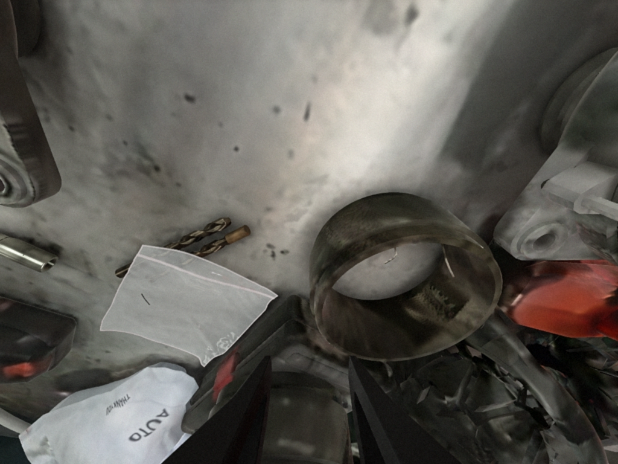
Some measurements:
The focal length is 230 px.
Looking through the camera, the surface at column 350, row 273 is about 20.1 cm away.
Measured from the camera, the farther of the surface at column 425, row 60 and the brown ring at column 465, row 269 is the brown ring at column 465, row 269.
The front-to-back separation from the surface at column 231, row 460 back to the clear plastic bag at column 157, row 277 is 11.9 cm.
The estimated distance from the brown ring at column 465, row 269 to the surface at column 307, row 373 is 14.6 cm.
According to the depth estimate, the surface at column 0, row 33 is 7.2 cm from the camera.
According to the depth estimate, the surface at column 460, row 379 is 17.0 cm from the camera.
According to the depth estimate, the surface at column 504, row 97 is 13.2 cm from the camera.
